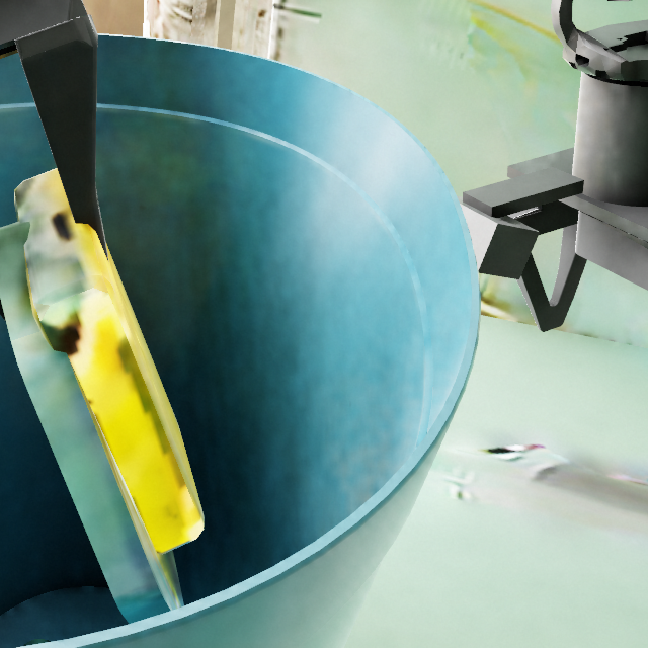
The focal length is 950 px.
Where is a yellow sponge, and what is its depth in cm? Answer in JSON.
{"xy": [113, 362], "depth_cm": 25.7}
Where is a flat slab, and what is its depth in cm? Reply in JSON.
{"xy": [158, 591], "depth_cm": 27.5}
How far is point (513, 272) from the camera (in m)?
0.405
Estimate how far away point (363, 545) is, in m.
0.154
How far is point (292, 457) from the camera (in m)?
0.363
